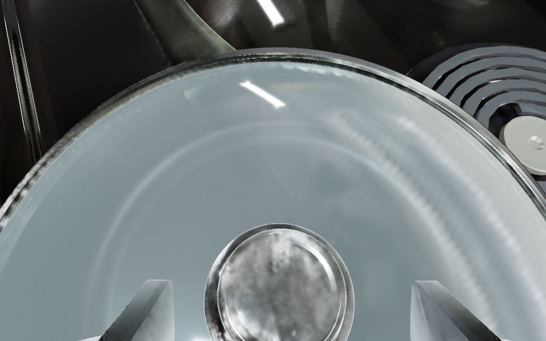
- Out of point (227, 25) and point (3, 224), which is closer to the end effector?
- Point (3, 224)
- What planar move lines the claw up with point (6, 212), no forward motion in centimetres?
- 12.9 cm left, then 1.9 cm up
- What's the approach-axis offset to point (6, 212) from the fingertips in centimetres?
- ~4.1 cm
